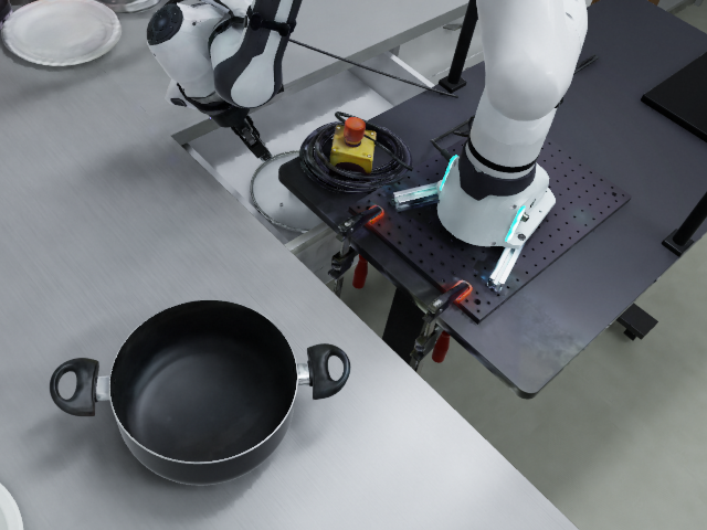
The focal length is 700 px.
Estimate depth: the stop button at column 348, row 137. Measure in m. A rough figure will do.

1.2 m

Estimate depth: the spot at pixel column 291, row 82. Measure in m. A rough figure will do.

1.5 m

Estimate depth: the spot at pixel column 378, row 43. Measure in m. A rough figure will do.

1.6 m

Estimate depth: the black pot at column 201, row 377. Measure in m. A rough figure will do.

1.0 m

